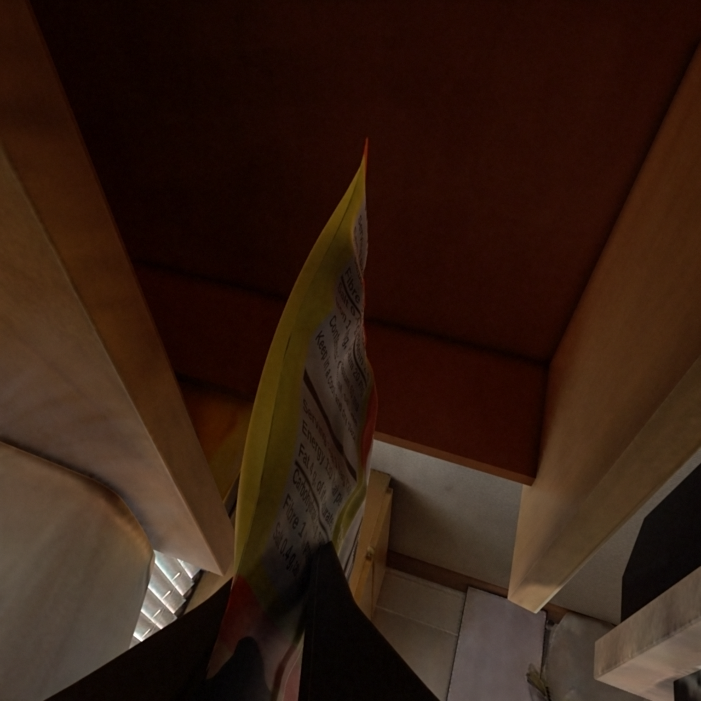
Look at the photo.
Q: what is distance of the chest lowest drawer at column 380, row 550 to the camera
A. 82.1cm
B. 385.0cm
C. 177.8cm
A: C
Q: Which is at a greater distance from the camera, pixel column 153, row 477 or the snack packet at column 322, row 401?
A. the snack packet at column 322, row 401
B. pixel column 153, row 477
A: B
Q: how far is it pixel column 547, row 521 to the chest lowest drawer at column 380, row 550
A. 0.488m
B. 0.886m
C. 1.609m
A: C
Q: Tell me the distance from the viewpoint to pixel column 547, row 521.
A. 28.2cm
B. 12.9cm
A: A
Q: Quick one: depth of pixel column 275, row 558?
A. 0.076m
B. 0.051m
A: A
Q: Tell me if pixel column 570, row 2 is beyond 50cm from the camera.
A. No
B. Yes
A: A
